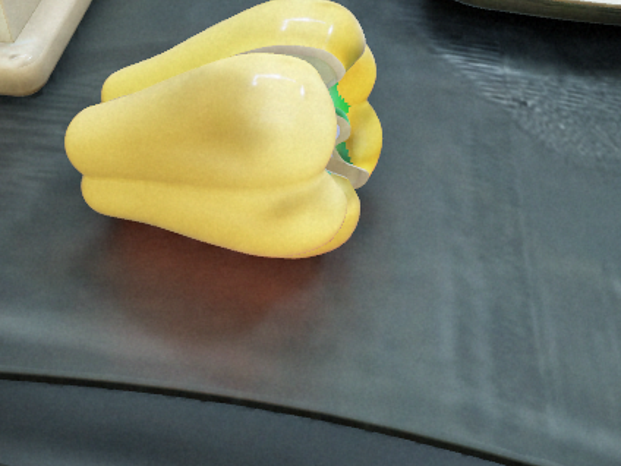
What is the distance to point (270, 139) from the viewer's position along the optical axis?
0.10 metres

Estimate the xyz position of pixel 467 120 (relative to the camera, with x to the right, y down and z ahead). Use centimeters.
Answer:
(4.2, -3.1, 17.8)

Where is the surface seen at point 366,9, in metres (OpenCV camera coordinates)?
(0.017, -0.074, 0.210)

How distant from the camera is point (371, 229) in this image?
0.15 meters

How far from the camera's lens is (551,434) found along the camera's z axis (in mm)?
122

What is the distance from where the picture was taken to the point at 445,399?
0.12 m

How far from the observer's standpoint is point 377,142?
14.1 centimetres

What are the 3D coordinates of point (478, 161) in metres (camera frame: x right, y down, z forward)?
(0.042, -0.018, 0.168)

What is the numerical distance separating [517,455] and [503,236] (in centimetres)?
5.2

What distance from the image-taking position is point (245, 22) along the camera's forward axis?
0.370ft

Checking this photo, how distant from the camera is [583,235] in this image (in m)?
0.16

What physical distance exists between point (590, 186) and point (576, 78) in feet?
0.15

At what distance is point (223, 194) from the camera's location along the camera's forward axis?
0.362ft

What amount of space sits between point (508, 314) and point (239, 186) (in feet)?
0.22

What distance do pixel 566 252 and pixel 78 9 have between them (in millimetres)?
151

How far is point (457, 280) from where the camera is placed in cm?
14.3
